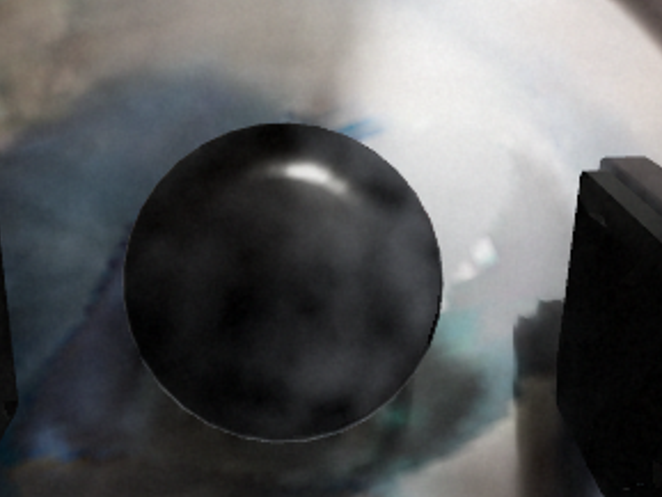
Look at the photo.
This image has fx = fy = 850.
- depth of the surface at 243,154 (mm): 76
- the surface at 227,363 → the surface at 243,154 length (mm): 18
- measured depth of the surface at 486,99 (mm): 97
- the surface at 216,221 depth (from camera) (mm): 74
- the surface at 83,358 camera distance (mm): 92
- the surface at 436,40 behind the surface at 227,363 (depth) (mm): 26
- distance from camera to the surface at 445,413 (mm): 92
